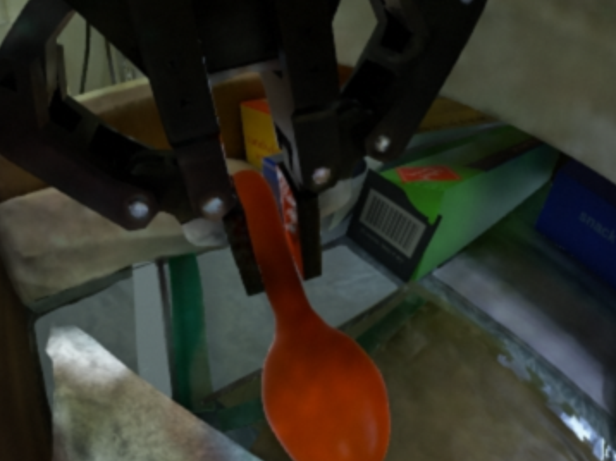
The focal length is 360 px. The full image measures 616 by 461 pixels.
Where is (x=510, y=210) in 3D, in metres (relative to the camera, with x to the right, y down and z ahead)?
(0.163, -0.019, 0.255)

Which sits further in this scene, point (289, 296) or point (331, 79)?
point (289, 296)

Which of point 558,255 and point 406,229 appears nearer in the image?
point 406,229

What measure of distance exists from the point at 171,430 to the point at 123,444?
1.7 cm

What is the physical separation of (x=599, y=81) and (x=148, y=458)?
206 mm

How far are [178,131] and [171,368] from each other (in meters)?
0.102

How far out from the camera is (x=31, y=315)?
147mm

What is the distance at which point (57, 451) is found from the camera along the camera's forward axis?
72mm

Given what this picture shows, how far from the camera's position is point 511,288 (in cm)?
18.4

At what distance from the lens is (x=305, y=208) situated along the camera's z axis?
0.102 metres

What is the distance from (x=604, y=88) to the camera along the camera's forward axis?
0.097m

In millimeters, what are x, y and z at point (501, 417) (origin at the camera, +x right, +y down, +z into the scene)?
(83, 74, 119)

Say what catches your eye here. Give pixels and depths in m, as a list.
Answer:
- orange spoon (351, 417): 0.075 m
- green box (462, 183): 0.157 m

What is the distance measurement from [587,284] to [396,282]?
0.486ft

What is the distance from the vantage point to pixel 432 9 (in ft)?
0.236

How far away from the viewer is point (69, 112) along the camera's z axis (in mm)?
76

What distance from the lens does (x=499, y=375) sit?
13.6cm

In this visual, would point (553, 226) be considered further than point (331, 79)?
Yes
